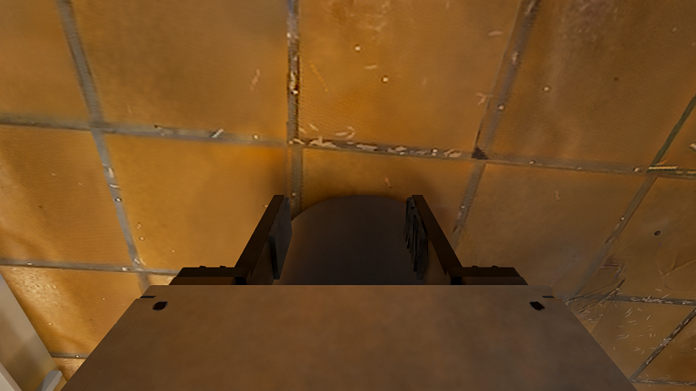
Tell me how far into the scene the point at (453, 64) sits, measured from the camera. ~0.506 m
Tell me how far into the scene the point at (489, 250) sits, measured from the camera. ~0.698 m
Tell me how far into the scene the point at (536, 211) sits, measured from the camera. ~0.647 m
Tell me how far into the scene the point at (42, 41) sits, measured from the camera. ~0.485 m
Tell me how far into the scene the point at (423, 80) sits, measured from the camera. ~0.518 m
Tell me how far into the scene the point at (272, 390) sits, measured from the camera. ~0.083 m
